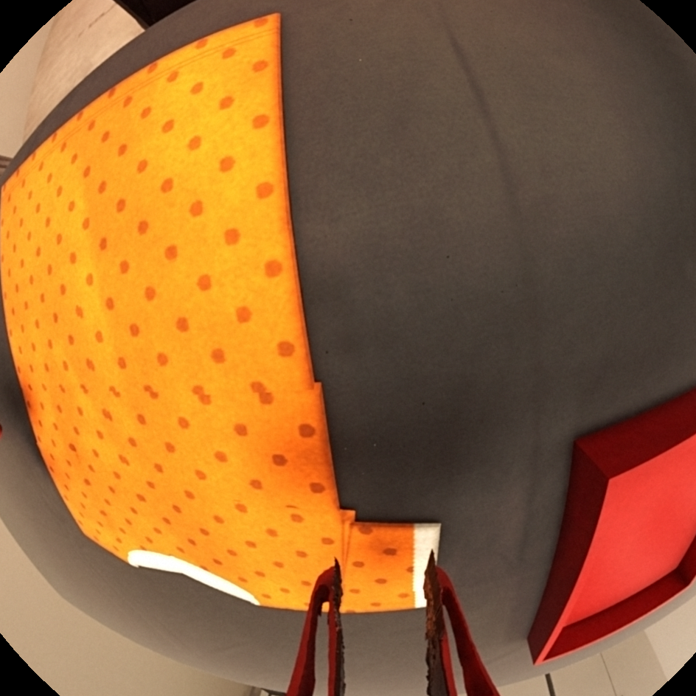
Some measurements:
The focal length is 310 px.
Q1. From where this photo was taken, how far away is the point at 192,158? Give it in mm.
A1. 120

Q2. Say whether the box located at 648,509 sits closer to the lens than the point at 383,627 does.
A2. yes

Q3. Hey, which is nearer the camera, the point at 171,610 or the point at 280,504?
A3. point at 280,504

Q4. What is the distance between the point at 192,158 and the box located at 648,509, measured point to point? Give it in mm.
A4. 380

Q5. In this photo, does the point at 365,380 lie less than 180 mm from the point the shot was taken from?
A5. yes

Q6. i need the depth for the point at 638,262
Give it in mm.
A6. 109

